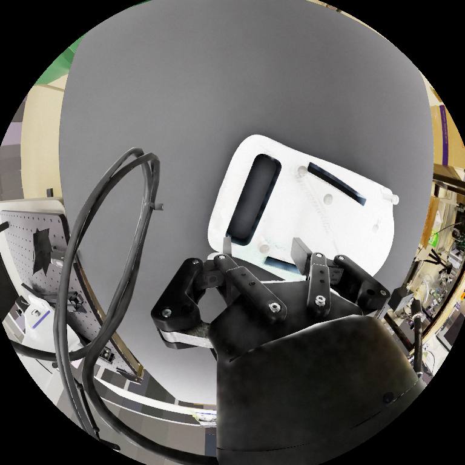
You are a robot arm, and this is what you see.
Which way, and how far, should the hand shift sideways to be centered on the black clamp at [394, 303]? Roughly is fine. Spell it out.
Right by thirty-six centimetres.
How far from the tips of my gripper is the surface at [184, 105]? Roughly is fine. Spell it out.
Seventeen centimetres.
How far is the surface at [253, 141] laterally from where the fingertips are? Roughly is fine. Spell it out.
Left by one centimetre.
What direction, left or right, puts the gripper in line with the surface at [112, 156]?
Left.
